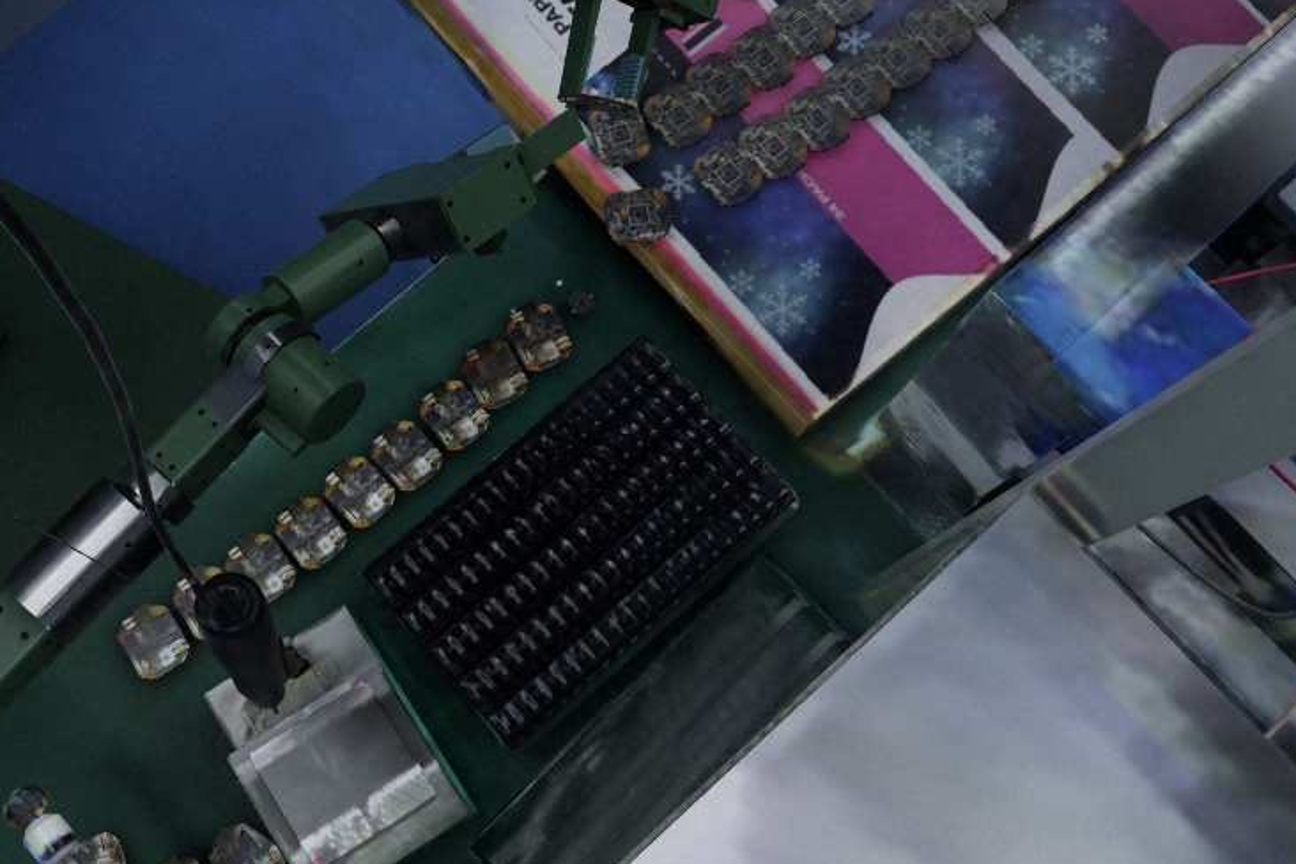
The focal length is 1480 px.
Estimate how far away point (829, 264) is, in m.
1.287
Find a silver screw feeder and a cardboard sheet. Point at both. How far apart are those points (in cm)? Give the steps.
Silver screw feeder: at (339, 650), depth ≈ 116.7 cm
Cardboard sheet: at (1040, 144), depth ≈ 131.0 cm
Gap in the image plane ≈ 74.2 cm
Depth gap = 131.0 − 116.7 = 14.3 cm
Distance = √(gap in the image plane² + depth gap²) = √(74.2² + 14.3²) = 75.6 cm
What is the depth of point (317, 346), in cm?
93.3
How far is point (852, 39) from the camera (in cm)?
133.2
